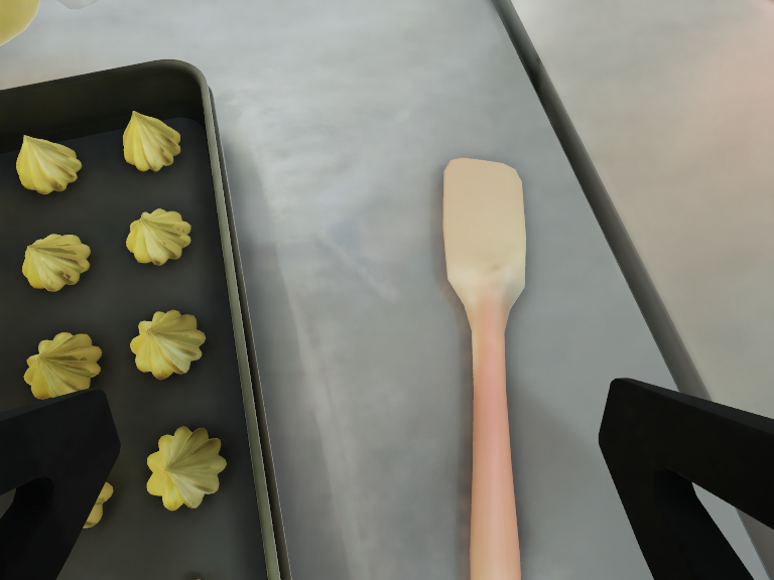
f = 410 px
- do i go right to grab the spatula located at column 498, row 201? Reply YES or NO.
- YES
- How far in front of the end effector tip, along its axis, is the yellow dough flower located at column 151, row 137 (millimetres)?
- roughly 194 mm
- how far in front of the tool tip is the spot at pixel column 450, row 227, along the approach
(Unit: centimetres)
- roughly 17.1 cm
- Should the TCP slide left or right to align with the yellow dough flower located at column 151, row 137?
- left
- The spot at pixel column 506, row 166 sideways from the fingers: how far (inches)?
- right by 3.2 in
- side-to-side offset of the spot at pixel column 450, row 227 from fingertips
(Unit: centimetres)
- right by 4.3 cm
